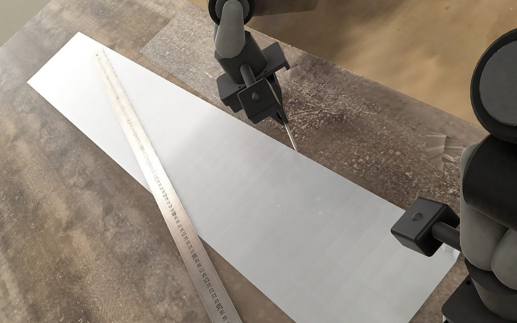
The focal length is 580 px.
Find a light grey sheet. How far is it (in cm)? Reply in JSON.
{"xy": [258, 217], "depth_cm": 81.5}
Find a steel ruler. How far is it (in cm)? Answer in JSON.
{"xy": [186, 241], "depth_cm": 85.3}
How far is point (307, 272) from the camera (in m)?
0.720
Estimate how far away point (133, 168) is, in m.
1.032
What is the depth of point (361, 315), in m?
0.651
